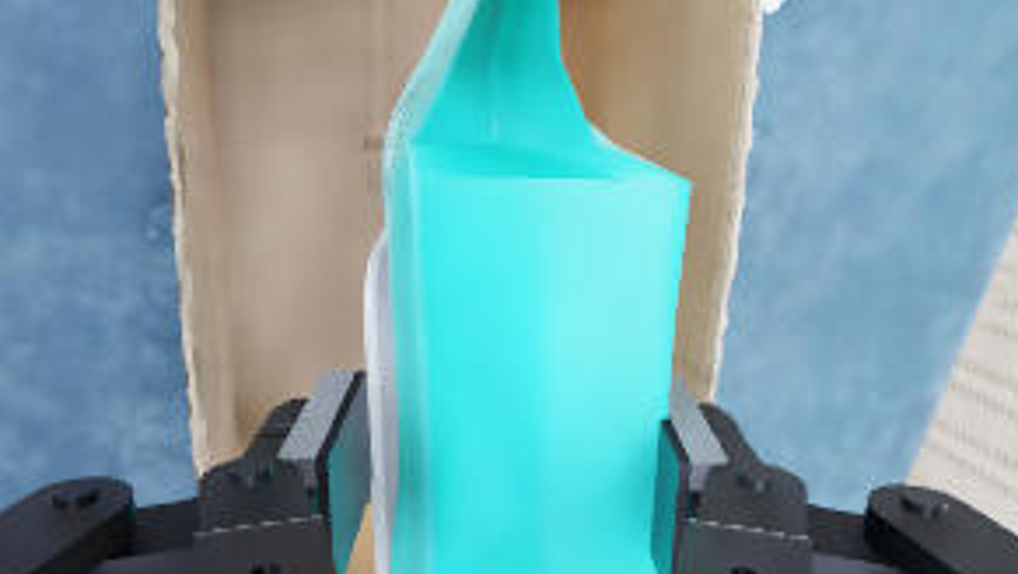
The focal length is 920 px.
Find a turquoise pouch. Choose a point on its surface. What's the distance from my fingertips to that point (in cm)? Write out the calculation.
Where the fingertips would meet: pixel (503, 437), depth ≈ 15.2 cm
Turquoise pouch: pixel (543, 404), depth ≈ 13.2 cm
Ahead = object depth - fingertip depth = 13.2 - 15.2 = -2.0 cm
Right of the fingertips ≈ 0.6 cm
Down from the fingertips ≈ -0.6 cm
Straight-line distance = √(ahead² + right² + down²) = √((-2.0)² + 0.6² + (-0.6)²) = 2.2 cm
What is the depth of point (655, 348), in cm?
13.0
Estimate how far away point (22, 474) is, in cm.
35.1
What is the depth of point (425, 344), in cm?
13.1
